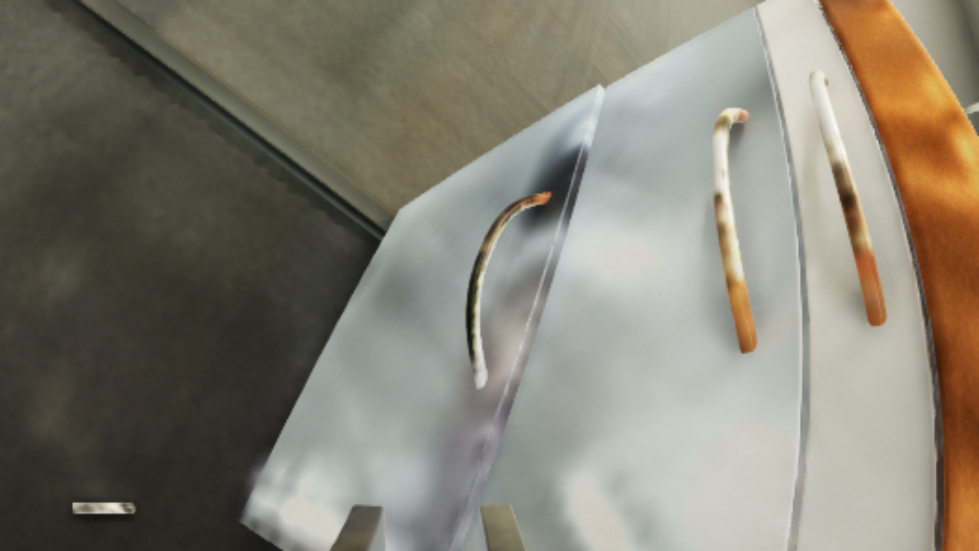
Question: Is the target, point <704, 309>, left or right of where the fingers are?
Answer: Right

Question: Is the target, point <406, 423>, left or right of where the fingers are?
Answer: Left

Question: Advance the TCP 3.8 centimetres along its approach direction: would it remain short of point <704, 309>? (yes/no)
Answer: Yes

Question: on the wrist cam picture how far up or down is point <704, 309> from where the fingers aim
Roughly is fine. Write numbers in words.
Answer: Up by six centimetres

Question: How far does the arm still need to advance before the fingertips are even with point <406, 423>? Roughly is fine. Write numbers in words.
Answer: Nineteen centimetres

